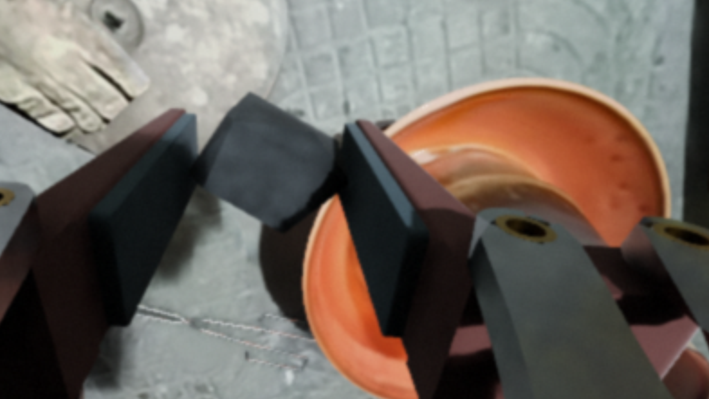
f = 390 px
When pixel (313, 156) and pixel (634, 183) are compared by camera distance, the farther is pixel (634, 183).
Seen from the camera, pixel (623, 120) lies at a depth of 34.5 cm.
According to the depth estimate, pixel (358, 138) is 9.3 cm from the camera.
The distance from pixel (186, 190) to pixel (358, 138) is 4.3 cm.
